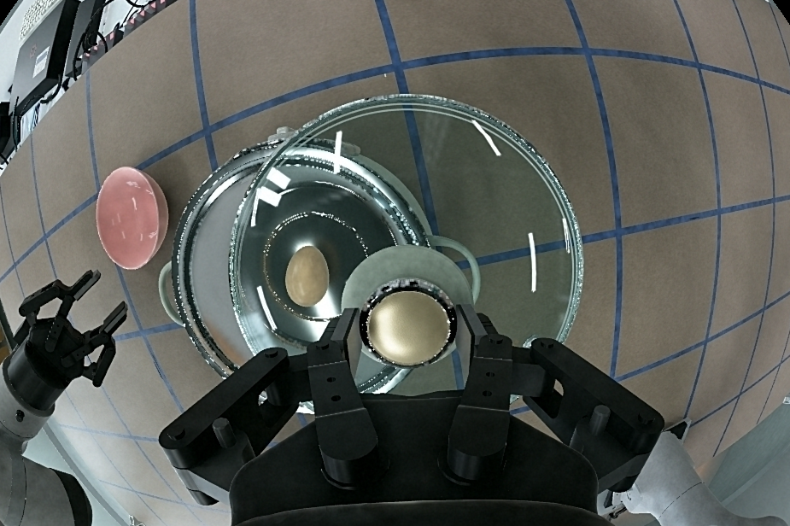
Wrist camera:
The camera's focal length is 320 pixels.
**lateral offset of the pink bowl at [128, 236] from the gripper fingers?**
390 millimetres left

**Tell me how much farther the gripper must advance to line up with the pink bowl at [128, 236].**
203 millimetres

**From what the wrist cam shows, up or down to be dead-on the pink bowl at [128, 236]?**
Up

